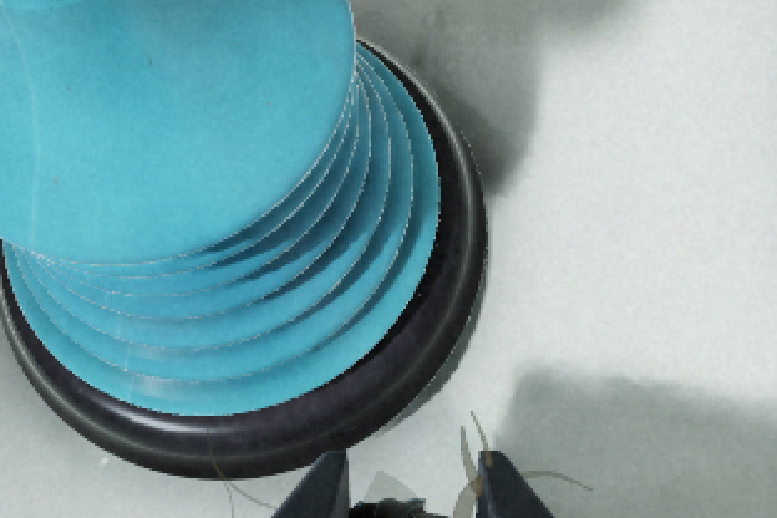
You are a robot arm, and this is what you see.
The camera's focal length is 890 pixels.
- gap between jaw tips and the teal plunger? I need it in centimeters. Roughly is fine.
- Distance is 5 cm.
